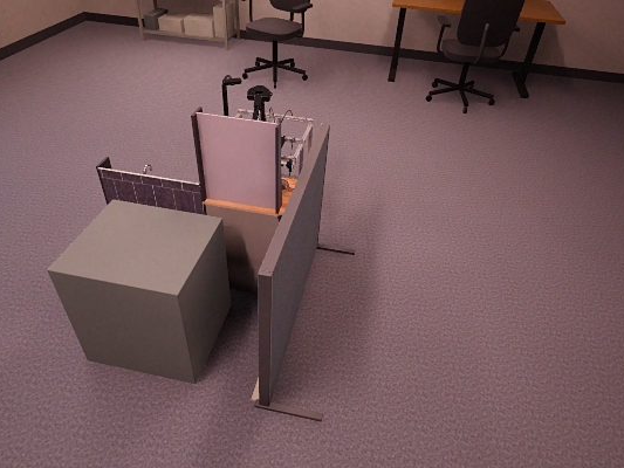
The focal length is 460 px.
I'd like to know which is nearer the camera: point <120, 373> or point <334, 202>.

point <120, 373>

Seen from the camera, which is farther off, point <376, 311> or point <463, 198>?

point <463, 198>

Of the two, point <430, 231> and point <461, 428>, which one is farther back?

point <430, 231>

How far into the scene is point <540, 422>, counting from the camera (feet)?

6.2 feet

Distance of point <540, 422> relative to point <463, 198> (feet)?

5.2 feet

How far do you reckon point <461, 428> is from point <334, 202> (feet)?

5.2 feet

